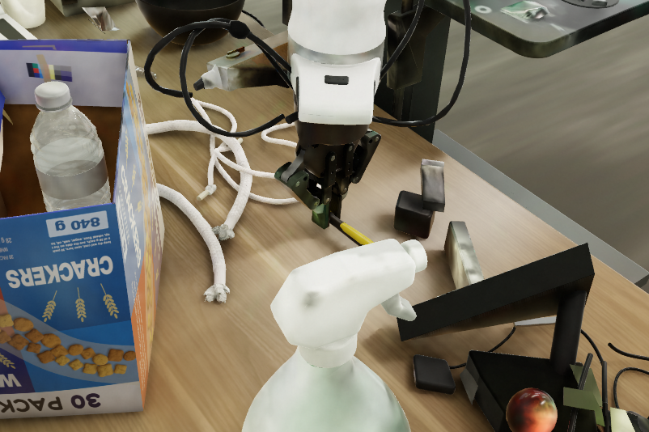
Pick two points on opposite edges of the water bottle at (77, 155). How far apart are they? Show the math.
Physical size ≈ 6.1 cm
Edges: (34, 164), (103, 151)
Size in pixels = √((103 − 34)² + (164 − 151)²) = 70 px
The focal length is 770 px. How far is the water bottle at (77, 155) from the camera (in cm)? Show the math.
Depth = focal length × physical size / size in pixels = 770 × 6.1 / 70 = 67.1 cm
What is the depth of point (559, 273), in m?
0.662
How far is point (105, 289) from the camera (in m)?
0.566
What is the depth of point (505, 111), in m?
2.221
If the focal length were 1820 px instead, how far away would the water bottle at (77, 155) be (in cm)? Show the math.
Depth = focal length × physical size / size in pixels = 1820 × 6.1 / 70 = 158.6 cm
